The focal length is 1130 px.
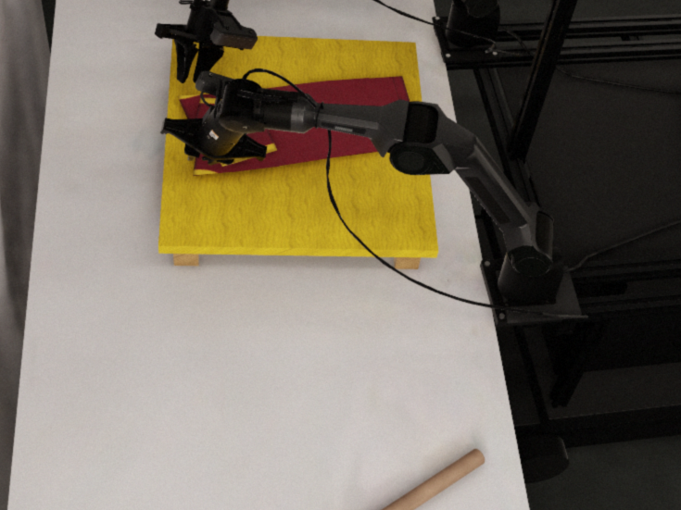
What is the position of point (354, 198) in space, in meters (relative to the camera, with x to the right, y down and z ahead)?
(0.023, -0.093, 1.867)

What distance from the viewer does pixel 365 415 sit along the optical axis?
5.671ft

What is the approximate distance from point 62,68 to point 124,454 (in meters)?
0.794

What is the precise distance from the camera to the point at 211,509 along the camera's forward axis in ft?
5.320

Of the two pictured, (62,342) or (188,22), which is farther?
(188,22)

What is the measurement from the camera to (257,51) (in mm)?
2047

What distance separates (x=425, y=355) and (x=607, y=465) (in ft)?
3.074

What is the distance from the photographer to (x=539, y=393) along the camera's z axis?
236.3 cm

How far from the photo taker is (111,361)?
5.733ft

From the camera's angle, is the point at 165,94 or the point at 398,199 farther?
the point at 165,94

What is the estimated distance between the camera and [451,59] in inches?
85.52

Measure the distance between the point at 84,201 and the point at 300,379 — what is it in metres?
0.494

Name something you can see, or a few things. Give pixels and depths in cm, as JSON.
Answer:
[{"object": "light brown rod", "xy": [426, 491], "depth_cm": 163.6}]

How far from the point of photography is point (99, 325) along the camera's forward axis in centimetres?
178.3

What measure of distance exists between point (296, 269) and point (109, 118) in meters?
0.461

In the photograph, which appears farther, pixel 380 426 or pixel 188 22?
pixel 188 22

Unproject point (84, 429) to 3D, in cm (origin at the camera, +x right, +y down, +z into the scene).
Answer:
(-37.5, 25.7, 167.8)

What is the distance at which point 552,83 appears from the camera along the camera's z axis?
2.204 metres
